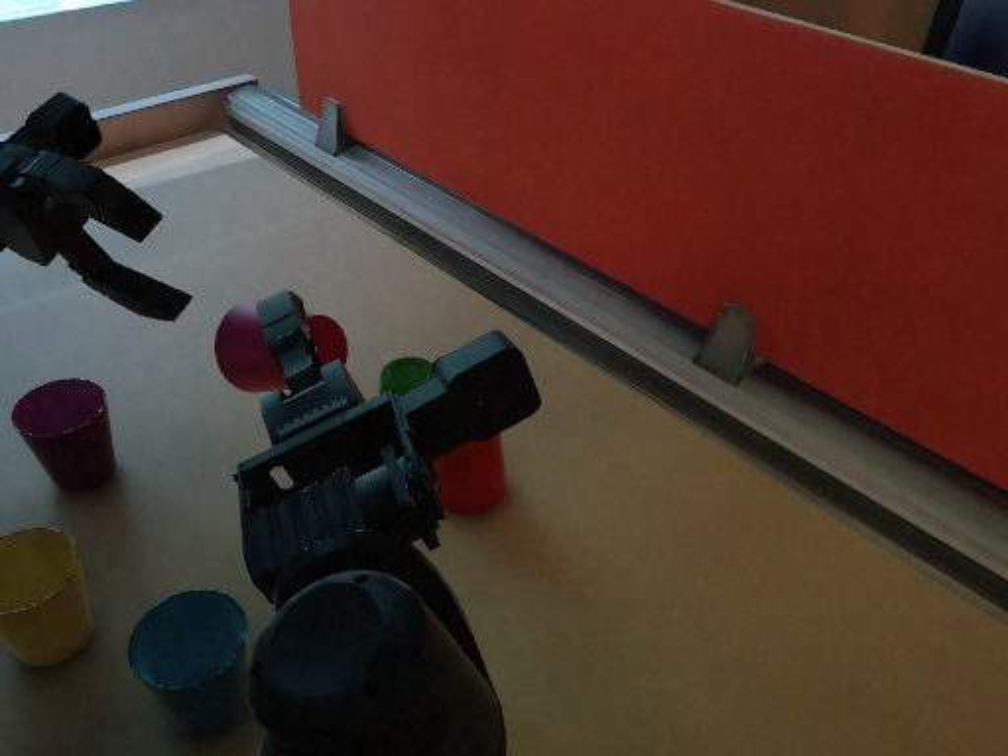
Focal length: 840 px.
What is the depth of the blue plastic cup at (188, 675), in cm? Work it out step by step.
Physical size ≈ 9.9 cm
Edges: (188, 590), (188, 734)
Apparent size = 734 − 590 = 144 px
Distance = focal length × physical size ÷ apparent size = 840 × 9.9 ÷ 144 = 57.8 cm
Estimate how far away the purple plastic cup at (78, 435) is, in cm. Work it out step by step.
Physical size ≈ 10.2 cm
Edges: (42, 384), (108, 478)
Apparent size = √((108 − 42)² + (478 − 384)²) = 115 px
Distance = focal length × physical size ÷ apparent size = 840 × 10.2 ÷ 115 = 74.5 cm
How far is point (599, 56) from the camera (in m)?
0.82
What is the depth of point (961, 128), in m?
0.61
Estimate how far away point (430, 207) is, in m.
1.10
